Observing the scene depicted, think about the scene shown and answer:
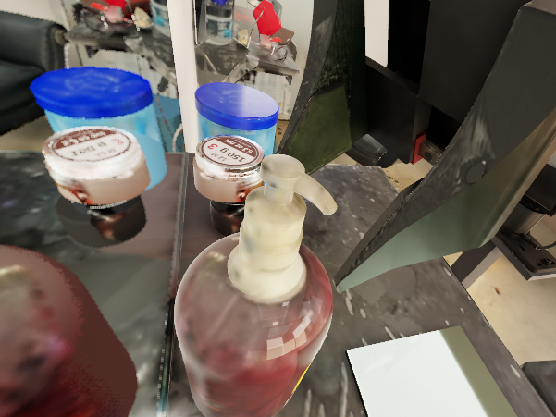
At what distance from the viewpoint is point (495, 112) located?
7.5 centimetres

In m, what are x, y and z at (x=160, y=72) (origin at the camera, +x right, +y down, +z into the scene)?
(-0.106, -0.133, 0.316)

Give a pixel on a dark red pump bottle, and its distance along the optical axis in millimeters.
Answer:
[256, 350], 145 millimeters

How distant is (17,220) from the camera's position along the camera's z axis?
0.289 feet

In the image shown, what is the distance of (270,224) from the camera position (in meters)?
0.126

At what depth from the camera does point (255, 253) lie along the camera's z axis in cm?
13.9

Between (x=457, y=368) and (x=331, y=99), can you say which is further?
(x=457, y=368)

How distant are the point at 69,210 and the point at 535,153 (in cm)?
15.6

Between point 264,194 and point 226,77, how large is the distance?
1.150m

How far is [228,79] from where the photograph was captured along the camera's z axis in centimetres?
115.4

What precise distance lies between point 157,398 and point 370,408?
0.183 meters

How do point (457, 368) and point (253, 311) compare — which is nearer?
point (253, 311)

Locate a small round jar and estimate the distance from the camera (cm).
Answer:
(212, 184), 33.2 cm

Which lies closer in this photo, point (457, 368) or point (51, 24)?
point (51, 24)

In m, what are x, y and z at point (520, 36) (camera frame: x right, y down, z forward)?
(0.063, -0.044, 0.064)

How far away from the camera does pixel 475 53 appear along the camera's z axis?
90 millimetres

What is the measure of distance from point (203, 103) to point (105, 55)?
23.2 centimetres

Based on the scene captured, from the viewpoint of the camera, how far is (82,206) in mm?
126

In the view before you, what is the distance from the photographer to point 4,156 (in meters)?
0.085
